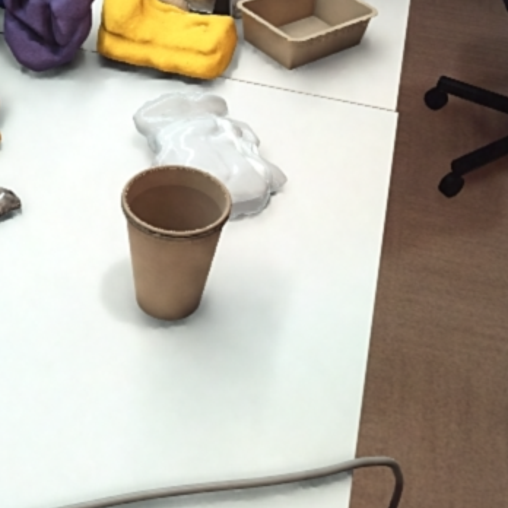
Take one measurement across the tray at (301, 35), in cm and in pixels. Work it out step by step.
Real span ~ 14.9 cm
Edge pixels: (246, 40), (367, 3)
Span in pixels = sqrt((367 - 246)**2 + (40 - 3)**2) = 127 px
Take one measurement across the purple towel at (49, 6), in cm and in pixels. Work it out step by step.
Real span ~ 9.0 cm
Edge pixels: (4, 9), (91, 4)
Span in pixels = sqrt((91 - 4)**2 + (9 - 4)**2) = 87 px
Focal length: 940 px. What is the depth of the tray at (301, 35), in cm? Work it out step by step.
Depth = focal length * real span / span in pixels = 940 * 14.9 / 127 = 110.3 cm
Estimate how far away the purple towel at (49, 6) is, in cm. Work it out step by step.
Depth = focal length * real span / span in pixels = 940 * 9.0 / 87 = 97.2 cm
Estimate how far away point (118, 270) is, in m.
0.779
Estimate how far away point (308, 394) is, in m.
0.696
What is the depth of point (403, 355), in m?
1.755
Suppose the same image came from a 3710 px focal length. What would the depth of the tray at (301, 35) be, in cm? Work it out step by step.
Depth = focal length * real span / span in pixels = 3710 * 14.9 / 127 = 435.3 cm
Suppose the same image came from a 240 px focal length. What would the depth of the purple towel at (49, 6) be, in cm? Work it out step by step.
Depth = focal length * real span / span in pixels = 240 * 9.0 / 87 = 24.8 cm
